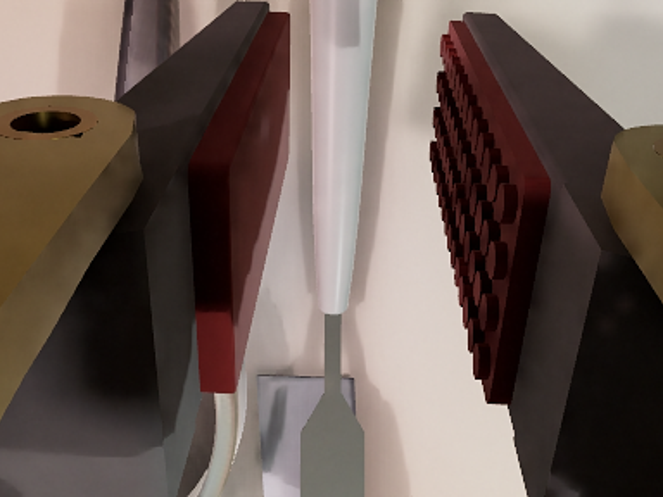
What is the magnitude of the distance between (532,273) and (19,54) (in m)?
0.13

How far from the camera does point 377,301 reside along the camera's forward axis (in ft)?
0.53

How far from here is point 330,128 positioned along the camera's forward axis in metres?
0.14

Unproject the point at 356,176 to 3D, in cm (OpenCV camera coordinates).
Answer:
(0.5, -1.4, 14.8)

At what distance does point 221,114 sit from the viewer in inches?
2.61

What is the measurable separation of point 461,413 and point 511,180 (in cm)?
11.4

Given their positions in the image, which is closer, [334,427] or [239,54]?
[239,54]

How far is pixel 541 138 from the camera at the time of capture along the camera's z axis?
61mm

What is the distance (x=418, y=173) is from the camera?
156 mm

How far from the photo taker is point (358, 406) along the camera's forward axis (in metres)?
0.17

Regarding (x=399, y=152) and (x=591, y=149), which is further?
(x=399, y=152)

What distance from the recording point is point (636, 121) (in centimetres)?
15.3

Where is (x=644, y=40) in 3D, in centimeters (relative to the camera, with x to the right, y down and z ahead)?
(6.2, -4.1, 15.0)

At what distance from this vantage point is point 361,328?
0.16 metres

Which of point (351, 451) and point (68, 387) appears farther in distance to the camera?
point (351, 451)

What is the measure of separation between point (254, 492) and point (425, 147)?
0.276 feet

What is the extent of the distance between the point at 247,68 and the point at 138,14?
5.7 cm
